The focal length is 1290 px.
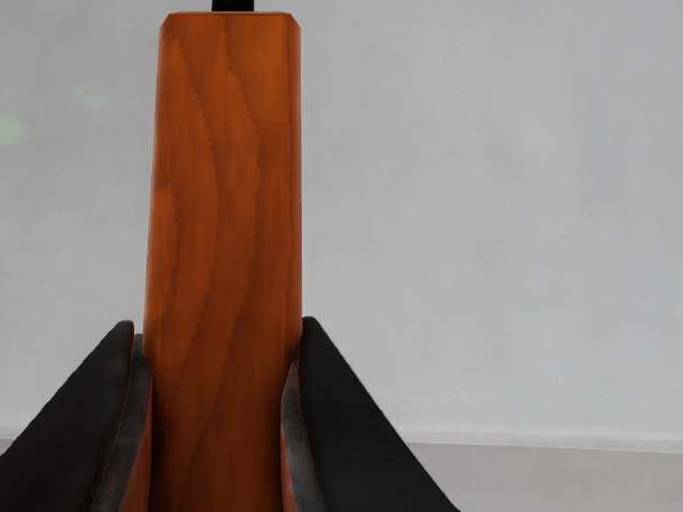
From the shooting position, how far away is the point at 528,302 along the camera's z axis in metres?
0.22

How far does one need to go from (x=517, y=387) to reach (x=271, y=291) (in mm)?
116

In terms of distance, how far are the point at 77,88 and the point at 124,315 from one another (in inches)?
1.54

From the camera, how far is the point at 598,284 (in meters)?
0.22

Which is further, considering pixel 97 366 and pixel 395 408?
pixel 395 408

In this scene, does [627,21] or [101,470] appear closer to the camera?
[101,470]

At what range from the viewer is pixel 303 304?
219 mm

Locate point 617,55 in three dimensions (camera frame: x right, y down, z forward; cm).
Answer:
(4.7, -3.4, 22.3)

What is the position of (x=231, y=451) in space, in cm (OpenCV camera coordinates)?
(-0.9, 1.6, 10.6)

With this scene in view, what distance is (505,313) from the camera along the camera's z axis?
0.727ft

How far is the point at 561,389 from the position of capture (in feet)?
0.73

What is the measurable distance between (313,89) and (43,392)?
2.71 inches

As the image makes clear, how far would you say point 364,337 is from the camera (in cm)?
22.0

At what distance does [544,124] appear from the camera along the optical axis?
222 mm

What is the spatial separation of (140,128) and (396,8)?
48 millimetres

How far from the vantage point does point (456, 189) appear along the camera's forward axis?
22.1cm
